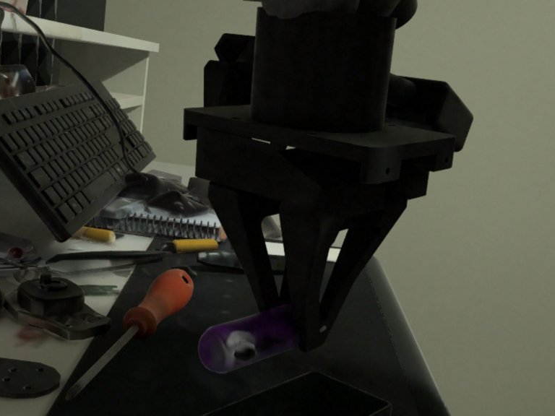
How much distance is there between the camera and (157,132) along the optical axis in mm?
1768

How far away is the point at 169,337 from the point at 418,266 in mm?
1388

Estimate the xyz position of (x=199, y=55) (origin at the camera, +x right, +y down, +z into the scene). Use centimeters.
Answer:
(-18.8, -36.8, 173.1)

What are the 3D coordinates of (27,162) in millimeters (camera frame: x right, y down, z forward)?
(-215, -39, 614)

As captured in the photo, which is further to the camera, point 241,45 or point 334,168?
point 241,45

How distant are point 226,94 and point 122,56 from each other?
0.84m

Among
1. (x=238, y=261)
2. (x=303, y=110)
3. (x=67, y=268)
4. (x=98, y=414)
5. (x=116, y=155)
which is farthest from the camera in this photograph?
(x=116, y=155)

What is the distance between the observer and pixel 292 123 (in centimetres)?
27.8

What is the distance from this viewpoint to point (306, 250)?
28.0 centimetres

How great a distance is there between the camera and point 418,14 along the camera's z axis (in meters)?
1.70

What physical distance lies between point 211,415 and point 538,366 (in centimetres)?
171.6

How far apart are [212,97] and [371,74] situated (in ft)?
0.76

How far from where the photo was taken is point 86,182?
2.360 ft

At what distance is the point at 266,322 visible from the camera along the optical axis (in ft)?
0.99

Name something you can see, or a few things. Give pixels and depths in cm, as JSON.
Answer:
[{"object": "black plate", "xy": [9, 378], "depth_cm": 40.1}, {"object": "purple battery", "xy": [229, 348], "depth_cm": 28.1}, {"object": "orange screwdriver", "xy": [166, 290], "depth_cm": 51.8}, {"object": "black mechanical component", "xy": [42, 303], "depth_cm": 48.4}]

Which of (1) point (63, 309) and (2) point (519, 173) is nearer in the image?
(1) point (63, 309)

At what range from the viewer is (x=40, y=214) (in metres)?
0.61

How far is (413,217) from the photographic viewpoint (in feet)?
5.88
